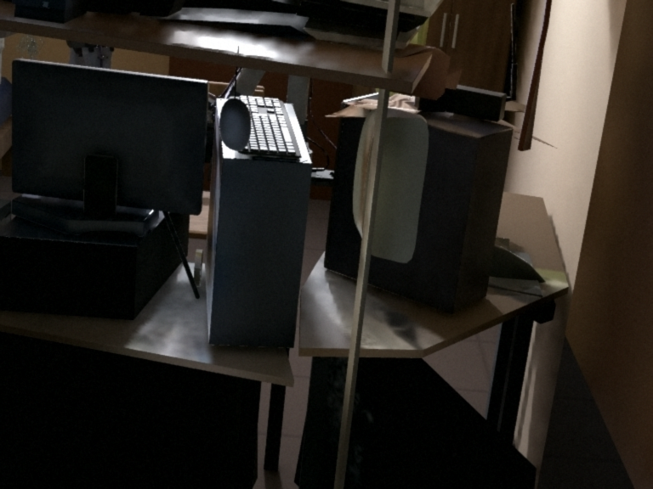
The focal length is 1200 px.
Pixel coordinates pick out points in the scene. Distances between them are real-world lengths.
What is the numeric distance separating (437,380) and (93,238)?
0.85 metres

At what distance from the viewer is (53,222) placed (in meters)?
2.64

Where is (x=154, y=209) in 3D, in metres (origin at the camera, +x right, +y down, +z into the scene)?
(-0.387, -0.079, 2.693)

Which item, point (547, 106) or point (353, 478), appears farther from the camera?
point (547, 106)

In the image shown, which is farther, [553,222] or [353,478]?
[553,222]

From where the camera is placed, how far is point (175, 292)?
2842 millimetres

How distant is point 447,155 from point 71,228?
841 millimetres

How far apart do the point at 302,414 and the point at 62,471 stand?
1072 millimetres

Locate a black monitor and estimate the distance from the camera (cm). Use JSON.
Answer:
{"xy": [123, 155], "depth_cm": 262.4}

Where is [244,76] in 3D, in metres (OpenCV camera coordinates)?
(-0.210, -0.430, 3.065)

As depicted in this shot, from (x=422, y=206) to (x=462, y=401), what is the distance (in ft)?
1.57

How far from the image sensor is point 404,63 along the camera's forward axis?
2.32m

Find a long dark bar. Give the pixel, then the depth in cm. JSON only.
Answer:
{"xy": [169, 222], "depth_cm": 279.0}

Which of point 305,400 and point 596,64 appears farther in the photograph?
point 305,400

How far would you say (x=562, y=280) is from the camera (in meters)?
3.00

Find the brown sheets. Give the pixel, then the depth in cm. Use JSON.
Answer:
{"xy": [364, 107], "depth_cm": 266.4}

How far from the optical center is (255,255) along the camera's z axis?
8.219 ft

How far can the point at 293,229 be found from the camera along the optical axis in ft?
8.18

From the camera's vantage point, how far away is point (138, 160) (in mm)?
2625

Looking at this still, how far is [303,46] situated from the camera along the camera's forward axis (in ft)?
7.75
